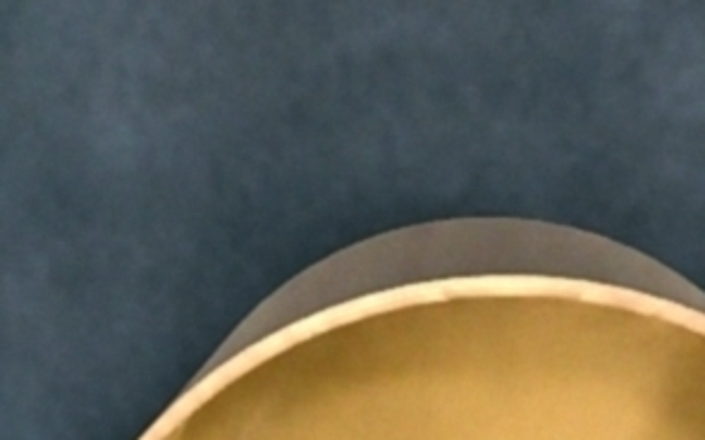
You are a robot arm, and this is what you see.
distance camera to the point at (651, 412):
105 mm
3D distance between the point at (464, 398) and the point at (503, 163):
21 mm
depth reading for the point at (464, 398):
106 mm
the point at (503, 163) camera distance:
109 mm
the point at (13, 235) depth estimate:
113 mm
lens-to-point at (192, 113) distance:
111 mm
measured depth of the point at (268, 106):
110 mm
